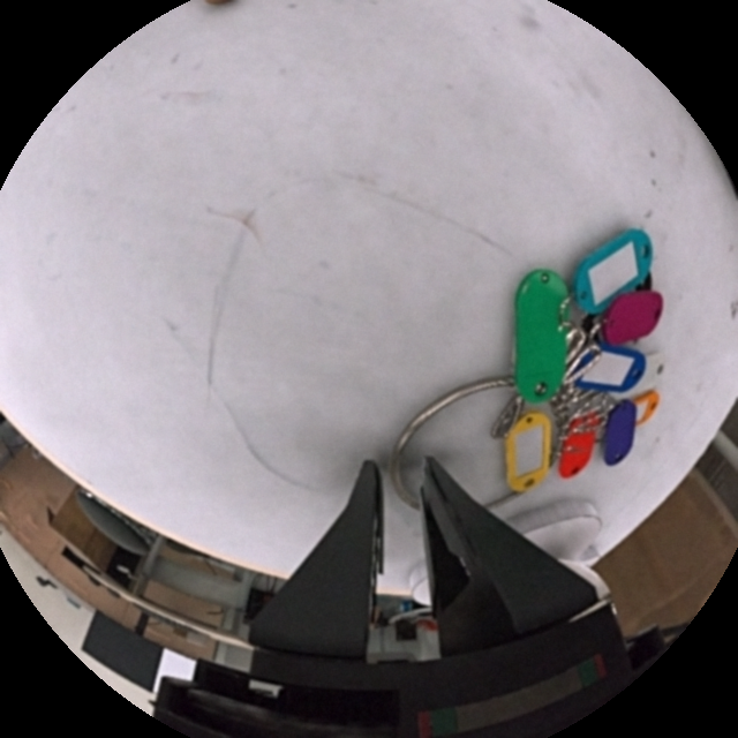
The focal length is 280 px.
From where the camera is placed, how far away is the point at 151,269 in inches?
2.95

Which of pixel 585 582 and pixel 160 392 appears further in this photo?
pixel 160 392

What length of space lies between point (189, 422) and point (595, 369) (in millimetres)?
174

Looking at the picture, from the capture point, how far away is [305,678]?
0.92 inches

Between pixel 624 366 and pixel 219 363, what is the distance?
0.540 feet

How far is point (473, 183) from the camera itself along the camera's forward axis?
0.066m

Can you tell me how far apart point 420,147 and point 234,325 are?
80 mm

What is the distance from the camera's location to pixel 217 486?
12.5 cm

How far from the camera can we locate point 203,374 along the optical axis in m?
0.094

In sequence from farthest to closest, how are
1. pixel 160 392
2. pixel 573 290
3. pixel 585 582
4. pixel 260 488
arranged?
pixel 260 488 > pixel 160 392 > pixel 573 290 > pixel 585 582

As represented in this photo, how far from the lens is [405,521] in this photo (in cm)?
13.8

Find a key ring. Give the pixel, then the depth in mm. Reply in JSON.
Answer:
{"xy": [612, 294], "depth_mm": 74}

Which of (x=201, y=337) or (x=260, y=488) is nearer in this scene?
(x=201, y=337)

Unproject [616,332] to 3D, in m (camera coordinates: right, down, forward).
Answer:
(0.095, -0.014, 0.078)

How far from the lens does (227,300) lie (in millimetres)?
82

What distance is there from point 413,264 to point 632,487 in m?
0.255

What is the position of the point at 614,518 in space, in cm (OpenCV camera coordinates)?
(23.6, 14.4, 17.2)

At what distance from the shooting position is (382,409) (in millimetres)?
102
